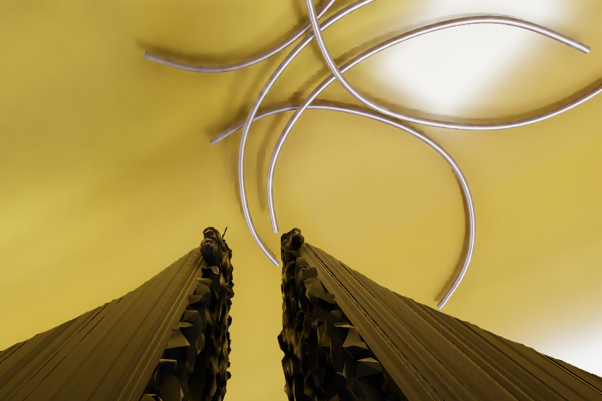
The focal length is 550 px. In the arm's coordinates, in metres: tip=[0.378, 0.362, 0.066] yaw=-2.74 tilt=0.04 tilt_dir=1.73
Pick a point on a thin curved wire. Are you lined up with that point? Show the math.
Thin curved wire: pixel (505, 126)
Going straight down, the gripper lands at: (253, 171)
Error right in the image ≈ 0.056 m
Error up in the image ≈ 0.013 m
Image right, in the arm's axes = (cos(yaw), sin(yaw)) = (cos(-2.74), sin(-2.74)) = (-0.920, -0.391)
Image up, in the arm's axes = (-sin(yaw), cos(yaw)) = (0.391, -0.920)
Move = error right × image right + error up × image up = 0.056 × (-0.920, -0.391) + 0.013 × (0.391, -0.920) = (-0.046, -0.034) m
Target = tip + move = (0.378, 0.362) + (-0.046, -0.034) = (0.332, 0.328) m
Length of the move = √((-0.046)² + (-0.034)²) = 0.057 m
Lined up (within 0.02 m)? 0.057 ≥ 0.02, so no
